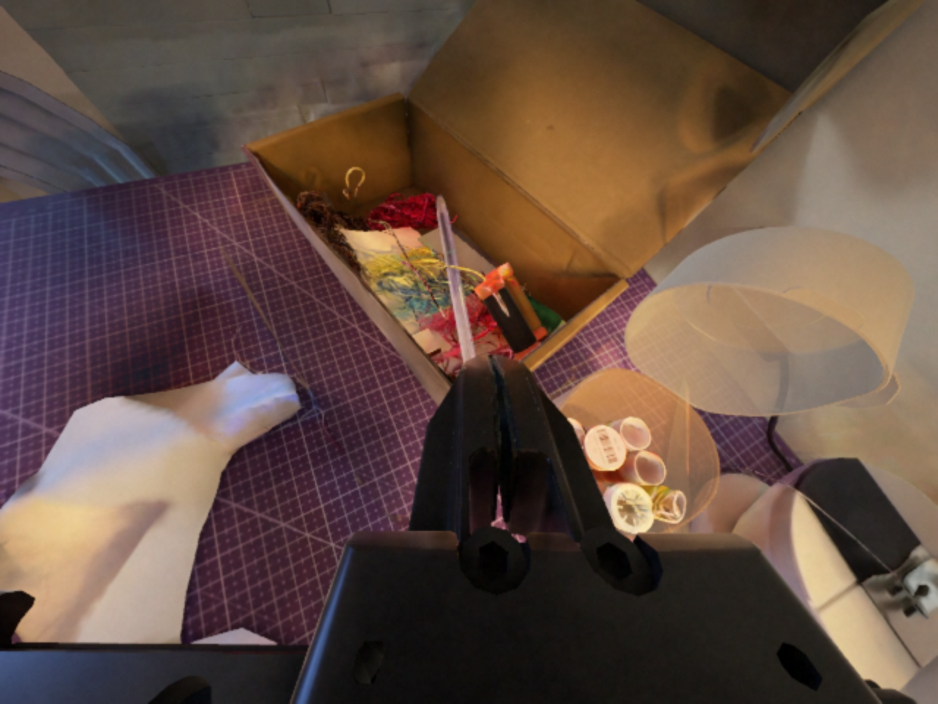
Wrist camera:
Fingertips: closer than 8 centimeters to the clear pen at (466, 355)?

yep

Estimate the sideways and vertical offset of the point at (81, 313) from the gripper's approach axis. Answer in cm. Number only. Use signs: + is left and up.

25.4, -1.6

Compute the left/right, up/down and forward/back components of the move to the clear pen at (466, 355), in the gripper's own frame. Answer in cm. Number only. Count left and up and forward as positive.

0.9, -3.1, 5.2

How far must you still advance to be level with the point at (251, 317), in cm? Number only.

8.8

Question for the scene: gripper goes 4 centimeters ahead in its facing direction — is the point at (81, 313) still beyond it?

yep

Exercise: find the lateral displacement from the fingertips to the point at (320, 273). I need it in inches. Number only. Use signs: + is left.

4.7

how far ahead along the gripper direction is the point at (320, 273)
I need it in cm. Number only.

12.2

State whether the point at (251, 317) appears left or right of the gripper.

left

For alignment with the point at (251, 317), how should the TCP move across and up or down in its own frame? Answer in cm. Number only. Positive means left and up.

15.5, -2.3

